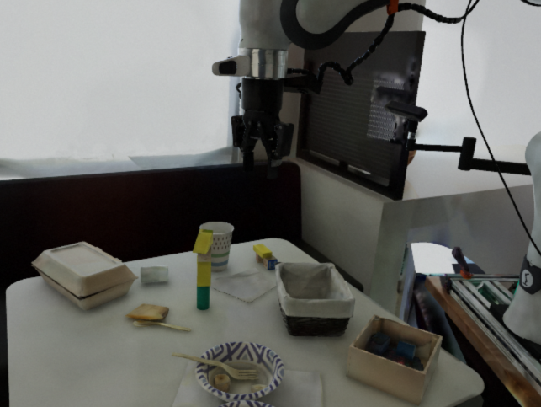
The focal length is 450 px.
Input: Which lies at a shorter distance from the camera: the yellow block seen at [200, 247] or the white napkin seen at [256, 281]? Tell me briefly.
Output: The yellow block.
Input: Which lies at a shorter distance from the camera: the point at [257, 298] or the wooden box seen at [404, 389]? Tell me briefly.
Output: The wooden box seen at [404, 389].
Input: Which lies at a shorter distance from the camera: the takeout box seen at [92, 286] or the point at [134, 219]? Tell me briefly.
Output: The takeout box seen at [92, 286].
Input: Which lies at a shorter distance from the camera: the point at [258, 277] or the point at [204, 318]? Tell me briefly.
Output: The point at [204, 318].
